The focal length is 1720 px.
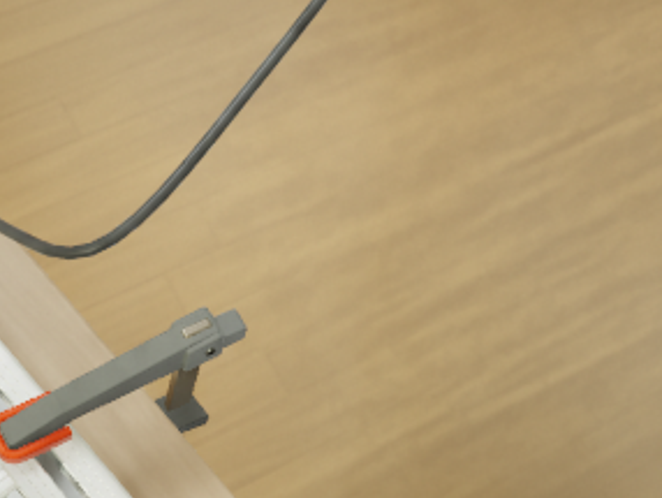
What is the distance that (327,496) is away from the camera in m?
1.659

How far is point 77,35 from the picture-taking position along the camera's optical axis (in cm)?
183.8

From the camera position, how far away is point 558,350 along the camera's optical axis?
5.787 feet

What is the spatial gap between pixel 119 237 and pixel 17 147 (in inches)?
44.29

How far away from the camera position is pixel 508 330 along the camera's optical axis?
176.5cm

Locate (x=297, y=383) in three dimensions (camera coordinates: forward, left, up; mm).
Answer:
(1704, 32, -131)

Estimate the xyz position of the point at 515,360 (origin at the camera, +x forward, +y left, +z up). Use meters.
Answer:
(1.752, -0.187, -0.113)

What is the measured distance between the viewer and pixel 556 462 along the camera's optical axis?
1.710 meters

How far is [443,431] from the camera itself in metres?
1.706

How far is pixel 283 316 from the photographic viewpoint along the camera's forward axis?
1733 millimetres

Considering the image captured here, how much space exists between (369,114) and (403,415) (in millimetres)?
343

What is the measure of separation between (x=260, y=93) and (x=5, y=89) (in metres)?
0.265

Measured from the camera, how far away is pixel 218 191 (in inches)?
70.20

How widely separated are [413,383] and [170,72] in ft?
1.392

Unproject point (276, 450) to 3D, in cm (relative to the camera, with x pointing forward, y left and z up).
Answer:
(167.1, 5.1, -19.2)

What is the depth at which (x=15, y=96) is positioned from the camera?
179.4cm
